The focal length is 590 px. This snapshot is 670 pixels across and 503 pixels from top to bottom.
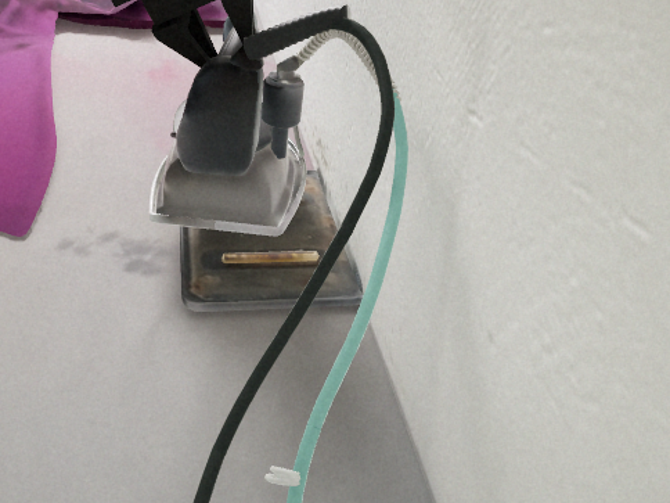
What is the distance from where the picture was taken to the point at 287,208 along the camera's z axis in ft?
1.686

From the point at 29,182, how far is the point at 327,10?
1.261 ft

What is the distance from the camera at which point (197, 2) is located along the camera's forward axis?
40.3cm

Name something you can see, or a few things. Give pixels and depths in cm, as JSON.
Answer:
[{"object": "black iron power cord", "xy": [296, 32], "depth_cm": 37.7}]

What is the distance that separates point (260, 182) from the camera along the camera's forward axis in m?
0.464

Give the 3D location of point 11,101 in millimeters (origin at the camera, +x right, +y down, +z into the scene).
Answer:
(-405, -187, 717)

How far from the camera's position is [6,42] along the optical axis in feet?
2.831

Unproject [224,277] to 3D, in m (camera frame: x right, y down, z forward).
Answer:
(-0.096, 0.023, 0.505)

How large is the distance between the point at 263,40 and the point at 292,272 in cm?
20.8

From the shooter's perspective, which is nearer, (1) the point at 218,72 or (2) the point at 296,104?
(1) the point at 218,72

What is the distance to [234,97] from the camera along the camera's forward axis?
15.61 inches

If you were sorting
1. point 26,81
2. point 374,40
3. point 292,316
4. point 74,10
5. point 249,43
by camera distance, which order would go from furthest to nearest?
point 74,10 → point 26,81 → point 249,43 → point 374,40 → point 292,316

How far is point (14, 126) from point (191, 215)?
34.3 centimetres

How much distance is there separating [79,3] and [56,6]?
0.036 m

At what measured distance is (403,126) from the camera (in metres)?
0.350

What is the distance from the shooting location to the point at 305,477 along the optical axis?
0.282 meters

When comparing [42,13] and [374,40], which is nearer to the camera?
[374,40]

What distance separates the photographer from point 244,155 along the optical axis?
1.385ft
